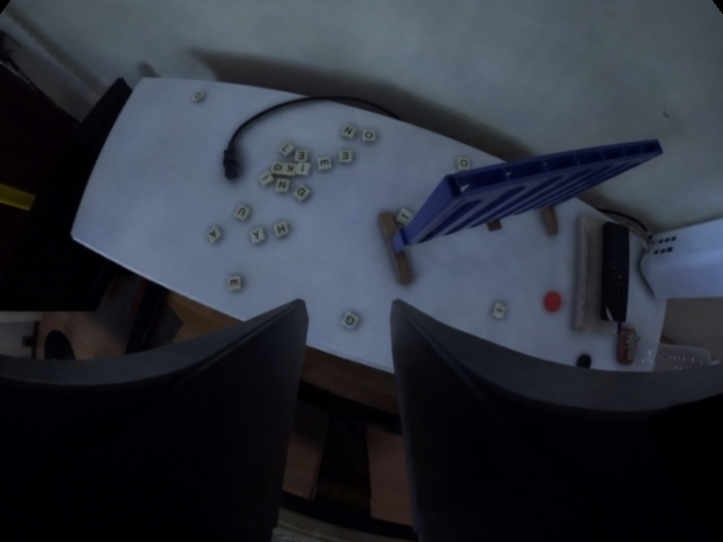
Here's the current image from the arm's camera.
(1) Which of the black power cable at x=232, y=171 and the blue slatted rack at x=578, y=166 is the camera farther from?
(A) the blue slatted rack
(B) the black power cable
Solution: B
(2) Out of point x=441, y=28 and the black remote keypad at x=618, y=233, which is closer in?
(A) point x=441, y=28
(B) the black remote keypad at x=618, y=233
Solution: A
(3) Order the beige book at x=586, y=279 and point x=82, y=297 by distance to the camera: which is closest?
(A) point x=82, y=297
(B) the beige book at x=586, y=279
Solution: B
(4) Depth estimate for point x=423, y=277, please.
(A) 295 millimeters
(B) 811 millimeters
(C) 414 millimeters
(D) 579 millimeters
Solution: C
